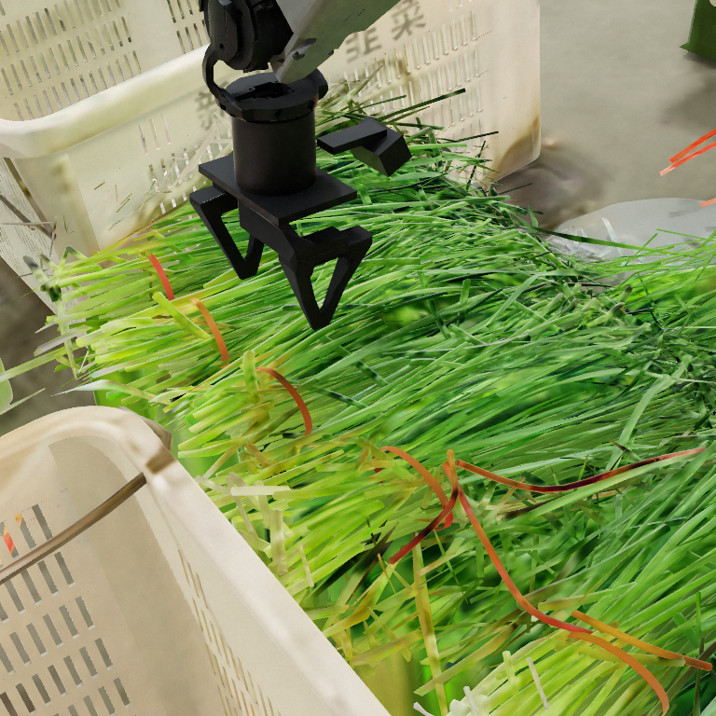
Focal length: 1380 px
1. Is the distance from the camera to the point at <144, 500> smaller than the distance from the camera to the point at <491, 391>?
Yes.
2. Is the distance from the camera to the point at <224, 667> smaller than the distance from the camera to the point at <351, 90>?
Yes.
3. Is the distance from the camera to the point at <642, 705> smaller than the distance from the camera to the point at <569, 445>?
Yes.
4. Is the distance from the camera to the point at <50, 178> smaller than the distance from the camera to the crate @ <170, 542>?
No.
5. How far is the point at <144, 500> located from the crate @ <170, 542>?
Approximately 3.4 cm.
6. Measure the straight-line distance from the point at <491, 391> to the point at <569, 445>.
Approximately 7.5 cm.
